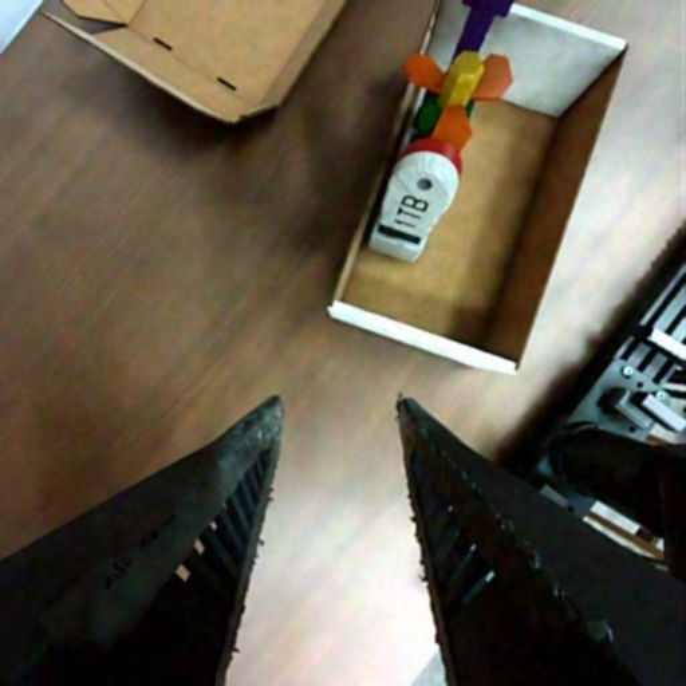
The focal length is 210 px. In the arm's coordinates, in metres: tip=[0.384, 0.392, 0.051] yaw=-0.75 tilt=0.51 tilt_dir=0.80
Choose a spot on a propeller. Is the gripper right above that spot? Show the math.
Propeller: at (461, 86)
Where the gripper would land: (343, 370)
Error right in the picture ~ 0.070 m
Error up in the picture ~ 0.189 m
Picture right, in the arm's axes = (cos(yaw), sin(yaw)) = (cos(-0.75), sin(-0.75)) = (0.732, -0.682)
Picture up, in the arm's axes = (-sin(yaw), cos(yaw)) = (0.682, 0.732)
Move = error right * picture right + error up * picture up = 0.070 * (0.732, -0.682) + 0.189 * (0.682, 0.732) = (0.180, 0.091) m
Goal = tip + move = (0.384, 0.392) + (0.180, 0.091) = (0.564, 0.483) m
Length of the move = sqrt(0.180**2 + 0.091**2) = 0.202 m
Lined up (within 0.02 m)? 0.202 >= 0.02, so no
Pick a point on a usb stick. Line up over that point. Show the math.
Usb stick: at (428, 165)
Where the gripper would land: (343, 370)
Error right in the picture ~ 0.049 m
Error up in the picture ~ 0.138 m
Picture right, in the arm's axes = (cos(yaw), sin(yaw)) = (cos(-0.75), sin(-0.75)) = (0.732, -0.682)
Picture up, in the arm's axes = (-sin(yaw), cos(yaw)) = (0.682, 0.732)
Move = error right * picture right + error up * picture up = 0.049 * (0.732, -0.682) + 0.138 * (0.682, 0.732) = (0.130, 0.068) m
Goal = tip + move = (0.384, 0.392) + (0.130, 0.068) = (0.514, 0.460) m
Length of the move = sqrt(0.130**2 + 0.068**2) = 0.147 m
Lined up already (within 0.02 m)? 0.147 >= 0.02, so no
